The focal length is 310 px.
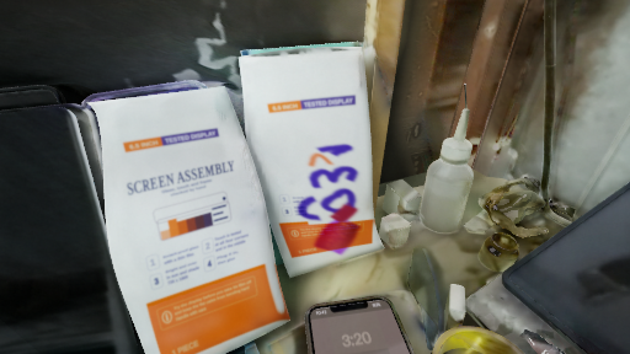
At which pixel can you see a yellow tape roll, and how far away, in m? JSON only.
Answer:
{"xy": [482, 344], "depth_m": 0.196}

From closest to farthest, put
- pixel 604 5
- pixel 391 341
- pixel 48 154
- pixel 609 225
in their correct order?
pixel 48 154
pixel 391 341
pixel 609 225
pixel 604 5

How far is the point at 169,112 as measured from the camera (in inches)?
6.96

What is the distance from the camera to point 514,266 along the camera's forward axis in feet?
0.721

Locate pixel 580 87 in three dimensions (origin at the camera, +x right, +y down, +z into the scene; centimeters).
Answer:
(23.8, -8.0, 27.9)

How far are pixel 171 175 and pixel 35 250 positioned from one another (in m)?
0.078

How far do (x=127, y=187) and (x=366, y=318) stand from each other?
165mm

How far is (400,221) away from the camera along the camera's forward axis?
273 millimetres

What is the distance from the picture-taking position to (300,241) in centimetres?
23.7

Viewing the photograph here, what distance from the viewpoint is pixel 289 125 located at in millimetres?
209

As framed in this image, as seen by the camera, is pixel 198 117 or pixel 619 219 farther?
pixel 619 219

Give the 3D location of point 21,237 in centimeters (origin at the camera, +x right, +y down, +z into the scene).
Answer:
(-15.2, 3.2, 16.1)

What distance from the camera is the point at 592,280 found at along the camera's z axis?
0.199m

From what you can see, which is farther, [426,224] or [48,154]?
[426,224]

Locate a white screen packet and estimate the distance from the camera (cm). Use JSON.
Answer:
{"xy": [311, 232], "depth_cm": 23.9}

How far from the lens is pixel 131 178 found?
16.9 cm

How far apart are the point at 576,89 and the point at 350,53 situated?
224mm

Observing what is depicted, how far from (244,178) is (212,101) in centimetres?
5.0

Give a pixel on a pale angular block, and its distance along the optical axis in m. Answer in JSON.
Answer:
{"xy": [407, 200], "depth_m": 0.282}

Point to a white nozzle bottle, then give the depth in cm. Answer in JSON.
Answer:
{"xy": [453, 198], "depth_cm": 26.7}

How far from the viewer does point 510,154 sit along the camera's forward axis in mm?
349

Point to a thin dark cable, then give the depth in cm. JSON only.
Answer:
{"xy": [548, 103], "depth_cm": 25.9}
